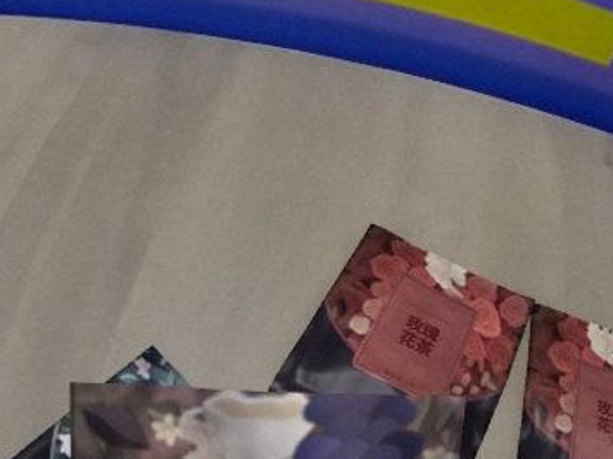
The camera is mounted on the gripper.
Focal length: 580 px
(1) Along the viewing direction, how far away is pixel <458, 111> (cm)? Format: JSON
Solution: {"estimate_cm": 31.2}
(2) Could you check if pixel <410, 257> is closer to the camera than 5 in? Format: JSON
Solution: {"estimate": false}
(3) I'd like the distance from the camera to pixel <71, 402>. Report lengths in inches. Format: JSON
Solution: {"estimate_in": 4.2}
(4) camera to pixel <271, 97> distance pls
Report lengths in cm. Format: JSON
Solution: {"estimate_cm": 30.1}
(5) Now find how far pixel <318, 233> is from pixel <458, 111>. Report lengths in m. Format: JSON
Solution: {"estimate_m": 0.120}
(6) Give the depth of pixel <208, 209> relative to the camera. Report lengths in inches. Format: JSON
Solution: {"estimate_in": 10.0}
